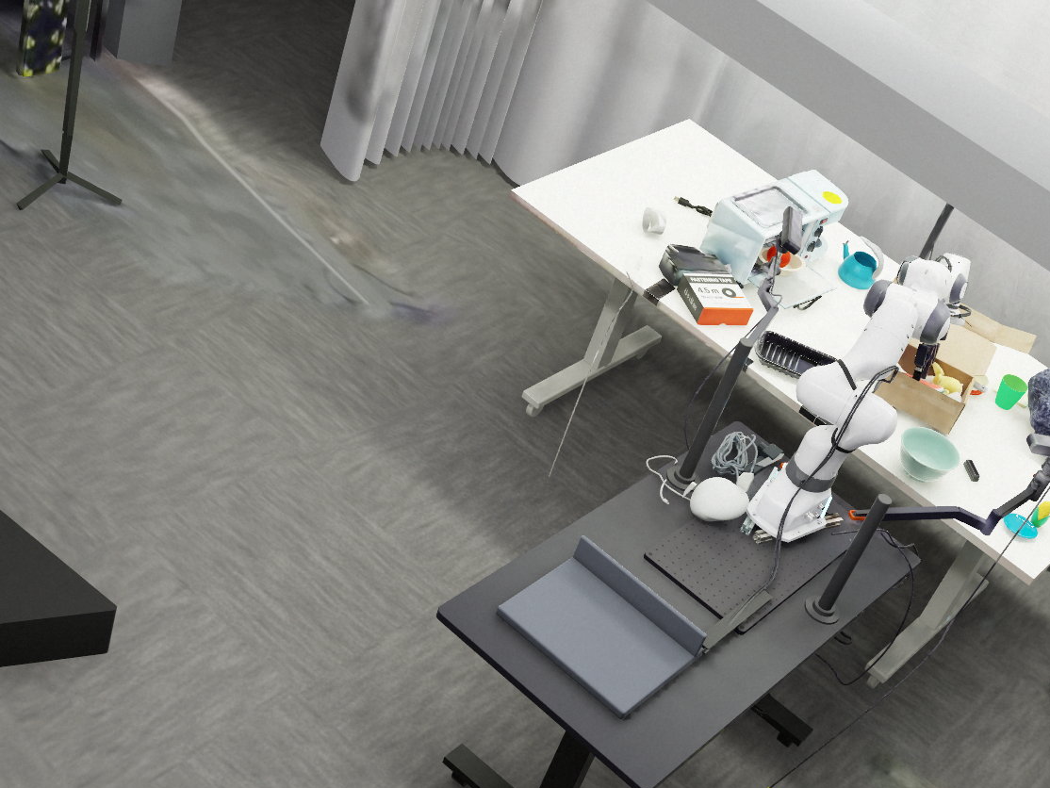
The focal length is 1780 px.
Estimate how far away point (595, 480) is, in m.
5.488
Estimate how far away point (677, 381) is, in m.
6.008
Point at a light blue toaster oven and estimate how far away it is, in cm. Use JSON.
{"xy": [833, 203], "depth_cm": 520.8}
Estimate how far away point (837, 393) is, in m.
4.189
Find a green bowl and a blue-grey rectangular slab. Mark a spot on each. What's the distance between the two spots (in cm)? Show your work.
Green bowl: pixel (936, 453), depth ≈ 471.4 cm
Blue-grey rectangular slab: pixel (602, 606), depth ≈ 397.9 cm
Offset across the image ≈ 94.8 cm
Depth offset = 471.4 - 397.9 = 73.5 cm
Straight-line distance = sqrt(offset across the image^2 + depth offset^2) = sqrt(94.8^2 + 73.5^2) = 120.0 cm
